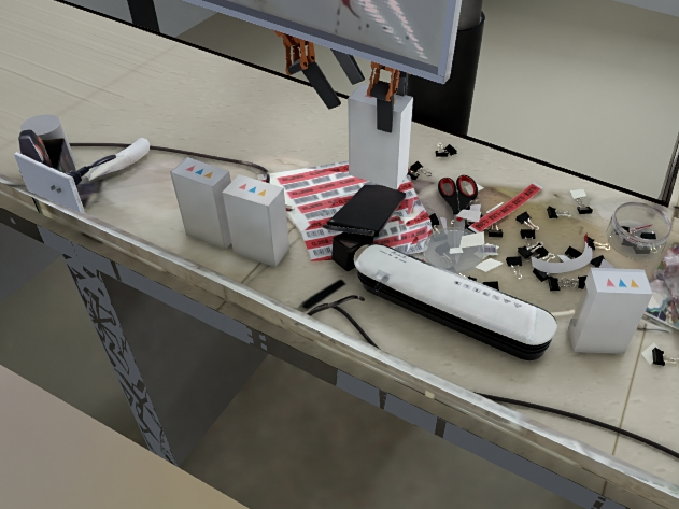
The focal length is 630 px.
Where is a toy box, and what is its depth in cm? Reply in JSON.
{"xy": [390, 152], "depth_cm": 89.9}
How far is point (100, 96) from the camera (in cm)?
135.6
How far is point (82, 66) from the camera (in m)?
1.439
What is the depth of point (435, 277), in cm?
96.0
